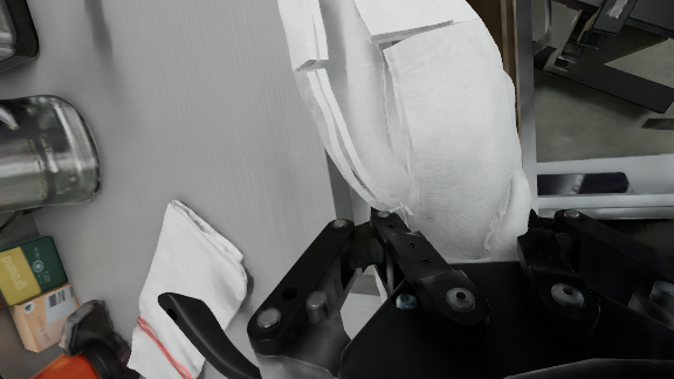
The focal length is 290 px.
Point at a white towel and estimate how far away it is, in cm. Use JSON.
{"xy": [397, 66], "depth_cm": 8.6}
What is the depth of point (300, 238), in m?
0.325
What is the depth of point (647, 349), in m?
0.066
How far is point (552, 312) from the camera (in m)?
0.067
